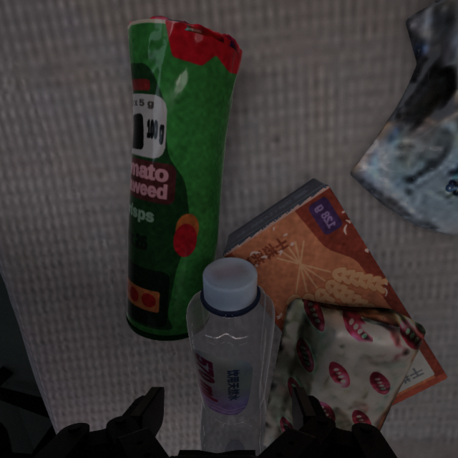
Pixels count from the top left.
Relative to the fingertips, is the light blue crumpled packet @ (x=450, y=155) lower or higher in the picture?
higher
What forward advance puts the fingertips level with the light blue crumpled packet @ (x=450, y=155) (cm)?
0.9 centimeters
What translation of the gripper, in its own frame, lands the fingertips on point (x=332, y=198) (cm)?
7.1 centimeters right, 13.1 centimeters up, 0.7 centimeters forward
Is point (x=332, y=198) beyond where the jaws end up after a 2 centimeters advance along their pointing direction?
no
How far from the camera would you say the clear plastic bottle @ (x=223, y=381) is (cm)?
19.0 centimeters
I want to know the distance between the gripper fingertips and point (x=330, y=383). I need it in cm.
7.6 centimeters
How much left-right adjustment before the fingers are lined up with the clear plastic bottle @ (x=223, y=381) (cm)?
0.4 centimeters left
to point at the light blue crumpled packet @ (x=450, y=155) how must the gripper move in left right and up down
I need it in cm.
15.8 centimeters right, 16.3 centimeters up
